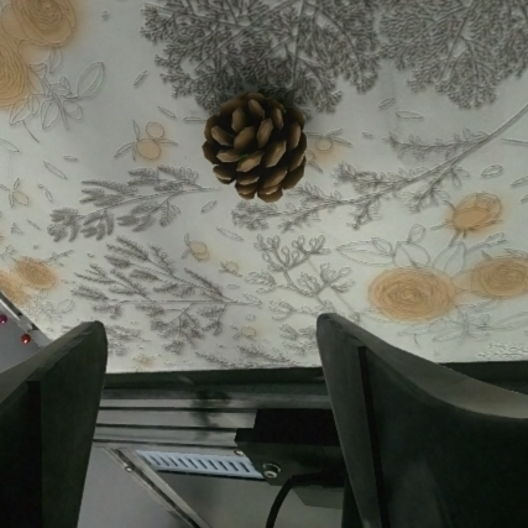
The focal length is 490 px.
* **width of the pine cone:** 0.036 meters
* **measured depth of the pine cone:** 0.166 meters
